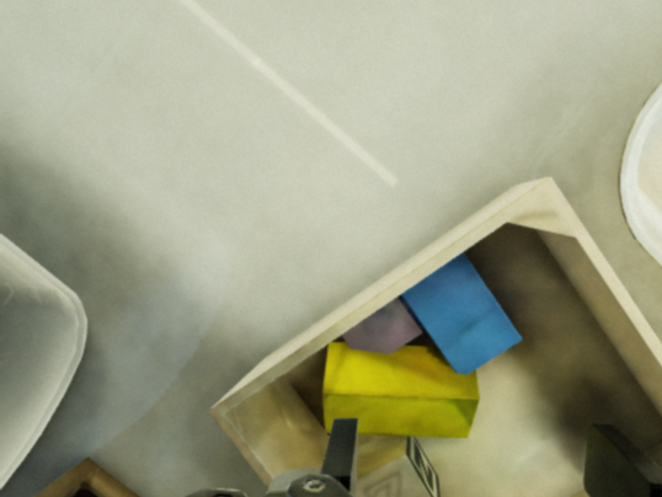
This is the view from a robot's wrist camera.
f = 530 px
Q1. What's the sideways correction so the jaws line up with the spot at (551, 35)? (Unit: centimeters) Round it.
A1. 4 cm right

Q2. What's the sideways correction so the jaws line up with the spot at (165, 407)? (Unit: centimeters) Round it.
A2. 13 cm left

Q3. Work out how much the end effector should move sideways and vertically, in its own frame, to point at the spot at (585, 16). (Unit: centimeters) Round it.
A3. 5 cm right; 15 cm up

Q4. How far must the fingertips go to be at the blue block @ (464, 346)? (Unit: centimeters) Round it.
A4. 5 cm

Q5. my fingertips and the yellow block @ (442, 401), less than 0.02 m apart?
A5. no

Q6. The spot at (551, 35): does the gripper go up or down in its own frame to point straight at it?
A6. up

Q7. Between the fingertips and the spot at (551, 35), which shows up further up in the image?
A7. the spot at (551, 35)

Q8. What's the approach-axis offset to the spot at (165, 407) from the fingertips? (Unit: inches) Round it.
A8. 3 in

